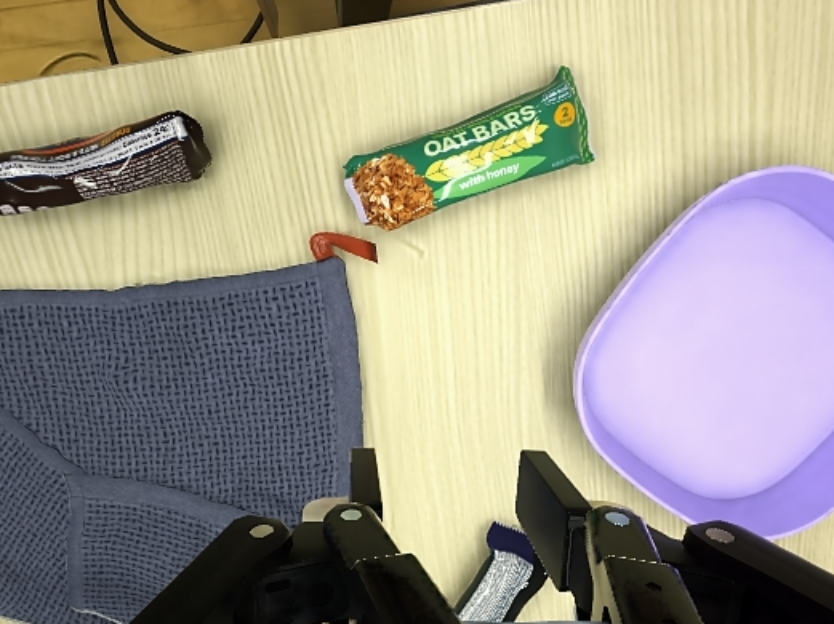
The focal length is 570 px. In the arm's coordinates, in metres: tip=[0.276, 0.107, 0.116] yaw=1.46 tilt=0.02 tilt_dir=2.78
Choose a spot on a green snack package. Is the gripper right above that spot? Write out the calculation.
Green snack package: pixel (561, 132)
Going straight down, the gripper lands at: (395, 359)
Error right in the image ≈ 0.076 m
Error up in the image ≈ 0.120 m
Image right, in the arm's axes = (cos(yaw), sin(yaw)) = (cos(1.46), sin(1.46)) = (0.111, 0.994)
Image up, in the arm's axes = (-sin(yaw), cos(yaw)) = (-0.994, 0.111)
Move = error right × image right + error up × image up = 0.076 × (0.111, 0.994) + 0.120 × (-0.994, 0.111) = (-0.111, 0.089) m
Goal = tip + move = (0.276, 0.107) + (-0.111, 0.089) = (0.165, 0.196) m
Length of the move = √((-0.111)² + 0.089²) = 0.142 m
Lined up (within 0.02 m)? 0.142 ≥ 0.02, so no
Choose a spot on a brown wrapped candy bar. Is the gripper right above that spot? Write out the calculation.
Brown wrapped candy bar: pixel (87, 160)
Going straight down, the gripper lands at: (395, 359)
Error right in the image ≈ -0.155 m
Error up in the image ≈ 0.102 m
Image right, in the arm's axes = (cos(yaw), sin(yaw)) = (cos(1.46), sin(1.46)) = (0.111, 0.994)
Image up, in the arm's axes = (-sin(yaw), cos(yaw)) = (-0.994, 0.111)
Move = error right × image right + error up × image up = -0.155 × (0.111, 0.994) + 0.102 × (-0.994, 0.111) = (-0.119, -0.143) m
Goal = tip + move = (0.276, 0.107) + (-0.119, -0.143) = (0.157, -0.036) m
Length of the move = √((-0.119)² + (-0.143)²) = 0.186 m
Lined up (within 0.02 m)? 0.186 ≥ 0.02, so no
